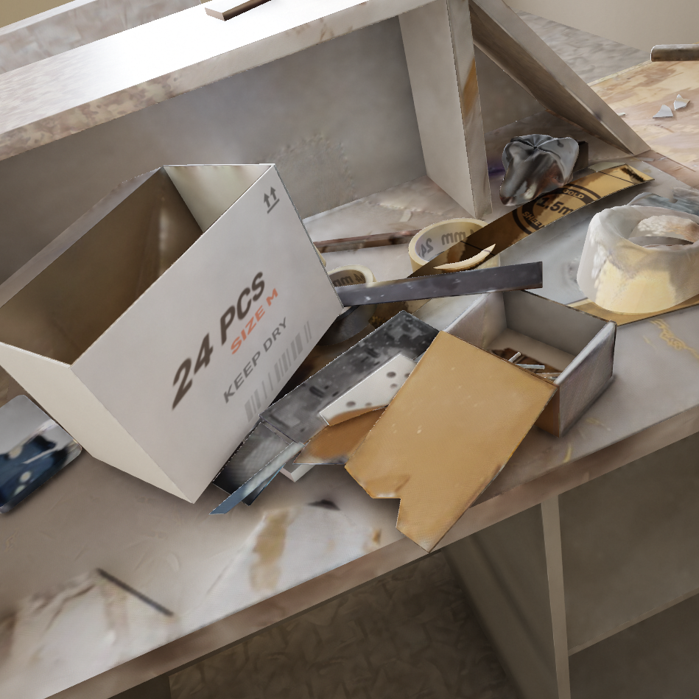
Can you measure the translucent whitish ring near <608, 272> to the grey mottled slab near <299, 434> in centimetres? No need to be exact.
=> 35 centimeters.
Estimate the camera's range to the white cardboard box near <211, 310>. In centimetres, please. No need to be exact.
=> 56 centimeters.
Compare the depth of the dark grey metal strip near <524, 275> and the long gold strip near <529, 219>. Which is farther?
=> The long gold strip.
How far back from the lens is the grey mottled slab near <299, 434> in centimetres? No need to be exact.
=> 58 centimeters.
